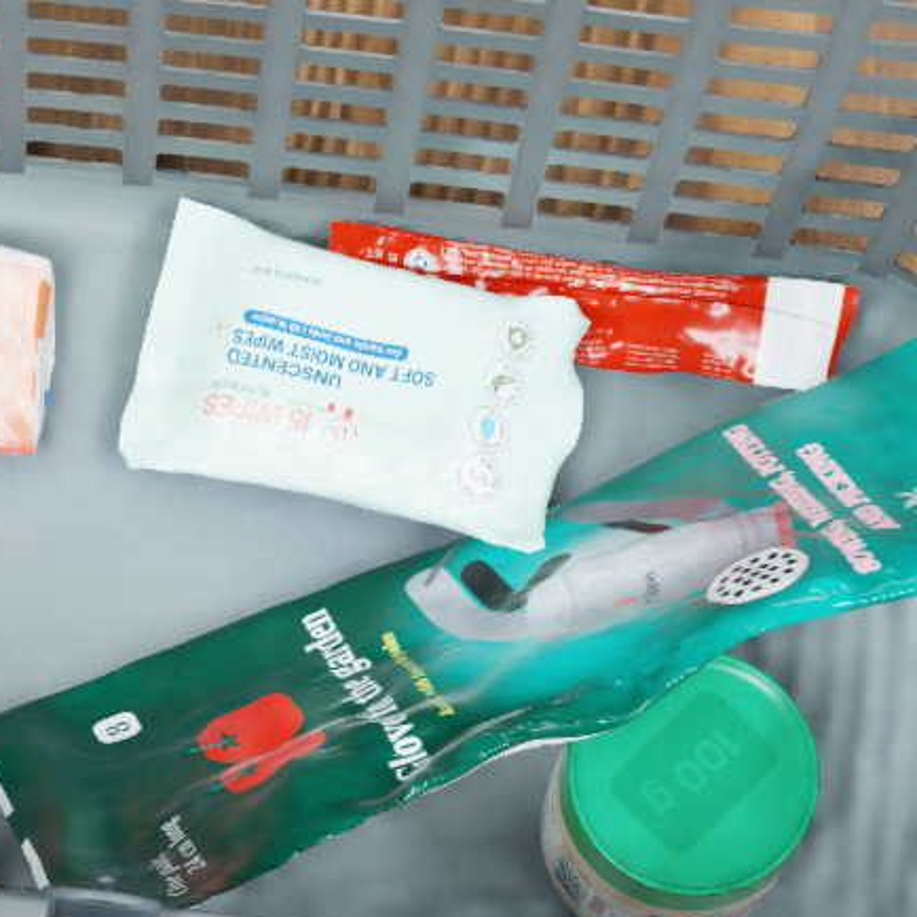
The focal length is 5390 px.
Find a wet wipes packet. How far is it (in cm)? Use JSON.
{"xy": [254, 356], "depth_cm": 149.5}
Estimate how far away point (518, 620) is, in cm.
144.6
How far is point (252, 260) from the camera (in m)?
1.507
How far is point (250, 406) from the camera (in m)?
1.492
